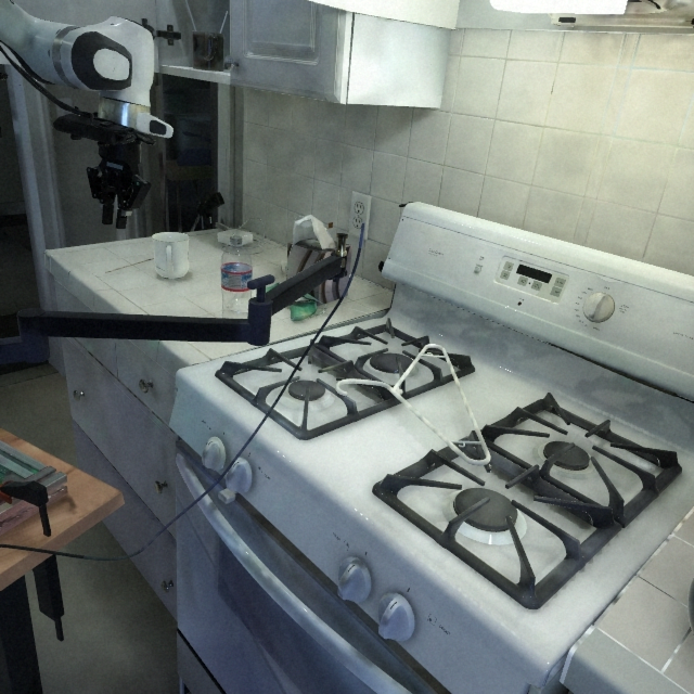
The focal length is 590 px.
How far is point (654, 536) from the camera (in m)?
0.779
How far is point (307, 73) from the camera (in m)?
1.135
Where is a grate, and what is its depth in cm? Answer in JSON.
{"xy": [628, 515], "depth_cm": 80.5}
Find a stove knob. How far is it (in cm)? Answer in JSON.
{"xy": [400, 615], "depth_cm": 69.5}
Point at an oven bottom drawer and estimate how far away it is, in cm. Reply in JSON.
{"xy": [192, 671], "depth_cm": 127.6}
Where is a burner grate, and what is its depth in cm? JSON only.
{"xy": [393, 484], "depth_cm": 79.7}
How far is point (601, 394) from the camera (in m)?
1.074
